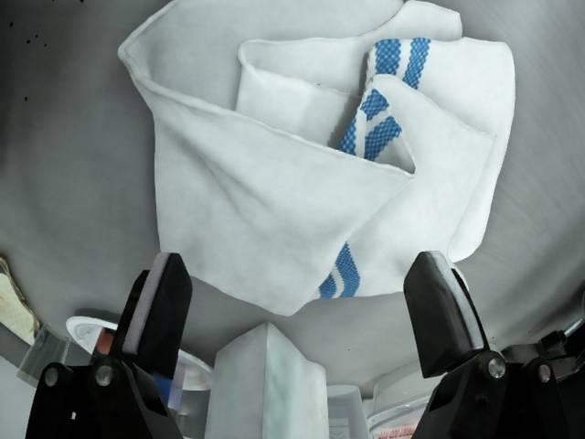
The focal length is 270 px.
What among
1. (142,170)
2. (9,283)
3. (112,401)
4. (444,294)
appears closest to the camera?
(112,401)

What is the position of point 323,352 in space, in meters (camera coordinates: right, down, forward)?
(0.034, 0.148, 0.272)

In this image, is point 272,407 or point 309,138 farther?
point 272,407

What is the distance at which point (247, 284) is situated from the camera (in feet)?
0.478

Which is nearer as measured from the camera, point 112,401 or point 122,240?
point 112,401

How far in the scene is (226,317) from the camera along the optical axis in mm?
224

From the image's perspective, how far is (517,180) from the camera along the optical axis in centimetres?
13.3

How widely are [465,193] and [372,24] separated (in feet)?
0.300

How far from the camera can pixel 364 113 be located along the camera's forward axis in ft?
0.289

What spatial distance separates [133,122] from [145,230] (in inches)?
2.96

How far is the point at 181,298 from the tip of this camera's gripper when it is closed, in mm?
44

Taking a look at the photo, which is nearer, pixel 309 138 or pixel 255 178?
pixel 255 178

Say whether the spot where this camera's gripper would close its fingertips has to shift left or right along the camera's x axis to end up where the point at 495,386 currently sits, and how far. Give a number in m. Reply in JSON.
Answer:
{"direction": "right", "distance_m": 0.046}

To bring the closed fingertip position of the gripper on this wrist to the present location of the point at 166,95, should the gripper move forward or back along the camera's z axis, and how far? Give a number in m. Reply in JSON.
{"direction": "back", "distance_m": 0.036}

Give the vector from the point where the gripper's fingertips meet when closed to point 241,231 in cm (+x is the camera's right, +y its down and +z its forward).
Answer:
(-2.5, -0.5, 2.5)

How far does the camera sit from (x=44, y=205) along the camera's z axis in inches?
5.71

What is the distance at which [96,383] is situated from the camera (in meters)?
0.043

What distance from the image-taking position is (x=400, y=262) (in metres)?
0.137

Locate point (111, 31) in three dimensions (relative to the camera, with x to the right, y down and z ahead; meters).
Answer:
(-0.085, -0.088, 0.083)

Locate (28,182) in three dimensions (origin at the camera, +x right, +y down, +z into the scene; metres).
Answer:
(-0.200, -0.028, 0.132)

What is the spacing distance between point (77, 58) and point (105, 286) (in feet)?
0.650

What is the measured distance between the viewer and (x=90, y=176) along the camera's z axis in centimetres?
13.2

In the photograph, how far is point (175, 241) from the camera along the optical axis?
0.143 m

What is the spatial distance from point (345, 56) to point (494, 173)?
10.6 centimetres

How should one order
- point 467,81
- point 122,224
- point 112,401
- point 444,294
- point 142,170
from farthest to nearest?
1. point 122,224
2. point 142,170
3. point 467,81
4. point 444,294
5. point 112,401

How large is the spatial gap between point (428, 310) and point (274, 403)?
0.168 m

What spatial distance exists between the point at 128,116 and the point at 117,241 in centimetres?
9.9
